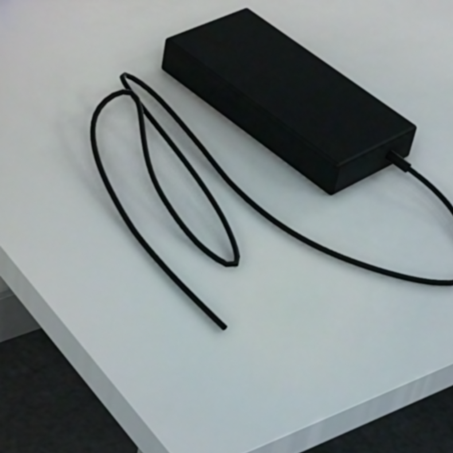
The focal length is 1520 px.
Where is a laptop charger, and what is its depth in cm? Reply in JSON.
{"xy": [281, 72], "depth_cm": 115.1}
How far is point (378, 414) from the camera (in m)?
0.974
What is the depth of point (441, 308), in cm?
103.1
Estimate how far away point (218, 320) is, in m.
0.974
